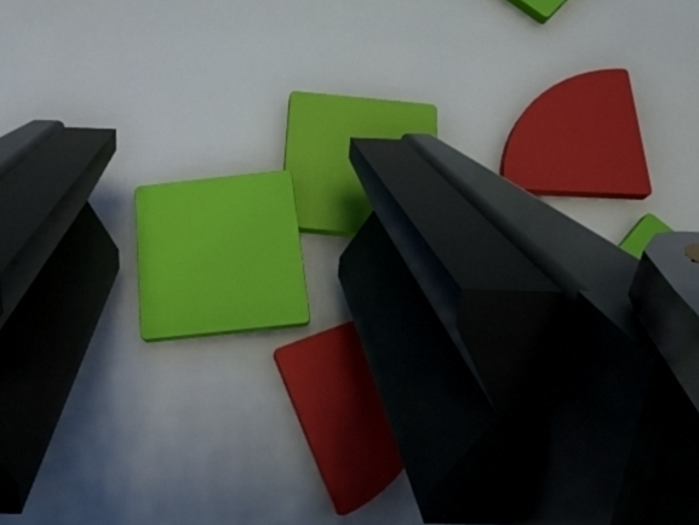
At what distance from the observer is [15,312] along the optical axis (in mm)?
66

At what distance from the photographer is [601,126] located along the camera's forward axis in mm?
133

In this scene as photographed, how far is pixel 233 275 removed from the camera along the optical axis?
0.361 feet

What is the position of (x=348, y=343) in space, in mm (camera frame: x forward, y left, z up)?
(111, 1, -13)

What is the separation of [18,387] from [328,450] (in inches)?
2.14

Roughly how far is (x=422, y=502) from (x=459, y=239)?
0.075ft

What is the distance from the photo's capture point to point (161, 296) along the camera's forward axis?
0.108 meters

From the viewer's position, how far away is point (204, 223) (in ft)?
0.370

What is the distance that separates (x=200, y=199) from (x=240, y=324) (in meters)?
0.022

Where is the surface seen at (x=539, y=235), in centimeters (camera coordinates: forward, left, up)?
(6.4, -1.6, 0.2)

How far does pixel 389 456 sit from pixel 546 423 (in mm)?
53

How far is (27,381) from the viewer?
63 mm

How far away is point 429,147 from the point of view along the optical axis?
0.096 m

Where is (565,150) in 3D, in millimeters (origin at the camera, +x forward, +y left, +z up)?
(130, -37, 20)

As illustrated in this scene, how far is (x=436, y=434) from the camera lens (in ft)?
0.210

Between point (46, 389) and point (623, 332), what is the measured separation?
0.050 meters

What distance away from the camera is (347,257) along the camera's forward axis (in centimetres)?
10.6
